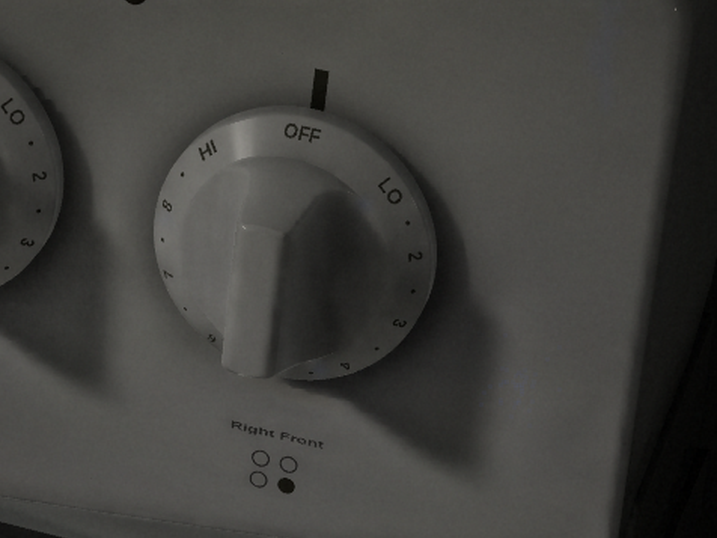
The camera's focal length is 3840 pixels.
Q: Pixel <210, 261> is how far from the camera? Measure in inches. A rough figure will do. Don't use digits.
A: twenty-eight inches
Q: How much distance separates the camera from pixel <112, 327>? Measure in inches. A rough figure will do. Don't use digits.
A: twenty-nine inches
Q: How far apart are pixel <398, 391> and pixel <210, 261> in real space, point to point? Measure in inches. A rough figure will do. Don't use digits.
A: two inches
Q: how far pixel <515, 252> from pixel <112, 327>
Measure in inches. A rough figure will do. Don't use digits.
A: three inches
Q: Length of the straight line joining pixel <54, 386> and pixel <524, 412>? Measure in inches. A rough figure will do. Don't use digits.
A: four inches
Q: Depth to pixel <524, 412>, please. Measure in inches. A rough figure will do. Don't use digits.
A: twenty-nine inches
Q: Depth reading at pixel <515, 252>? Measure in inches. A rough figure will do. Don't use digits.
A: twenty-eight inches
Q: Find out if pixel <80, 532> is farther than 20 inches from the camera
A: yes
